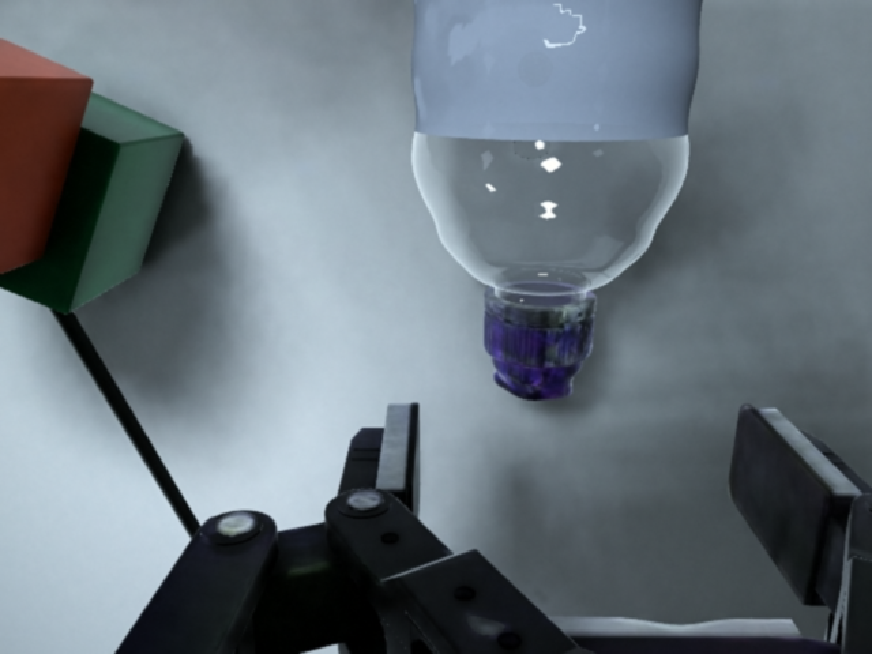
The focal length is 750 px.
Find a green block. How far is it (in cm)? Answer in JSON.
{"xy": [102, 190], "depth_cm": 19.3}
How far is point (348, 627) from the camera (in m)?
0.114
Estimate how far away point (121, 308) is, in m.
0.256
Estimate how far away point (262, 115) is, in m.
0.235
